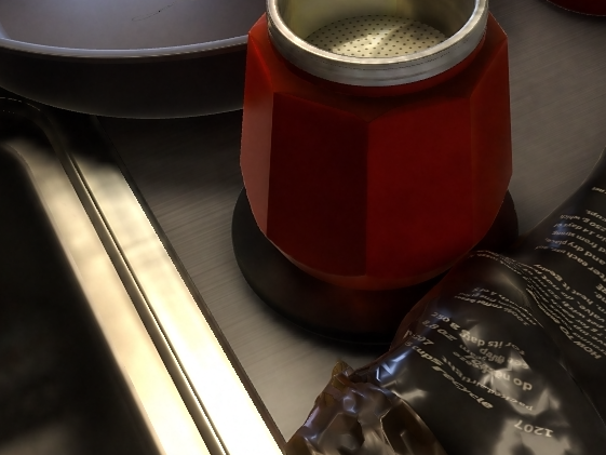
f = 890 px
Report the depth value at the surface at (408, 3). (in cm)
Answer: 32.1 cm
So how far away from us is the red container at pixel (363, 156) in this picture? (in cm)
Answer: 27.9 cm
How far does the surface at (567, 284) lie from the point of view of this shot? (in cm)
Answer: 31.8 cm
